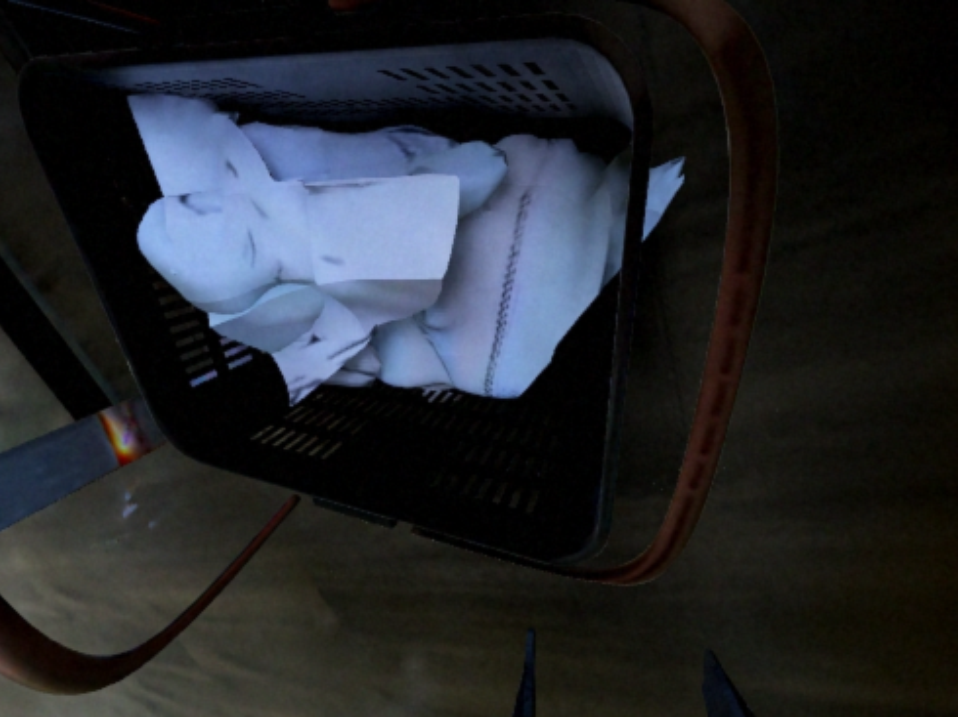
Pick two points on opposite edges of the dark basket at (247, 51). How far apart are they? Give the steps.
True size ≈ 25.9 cm
Opposite edges: (396, 25), (402, 521)
Apparent size = √((402 − 396)² + (521 − 25)²) = 496 px
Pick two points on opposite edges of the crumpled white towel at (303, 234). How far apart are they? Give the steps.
True size ≈ 19.3 cm
Opposite edges: (283, 378), (319, 129)
Apparent size = √((319 − 283)² + (378 − 129)²) = 252 px
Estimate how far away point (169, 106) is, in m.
0.28
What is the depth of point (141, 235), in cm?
29.6
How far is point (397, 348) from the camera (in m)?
0.38
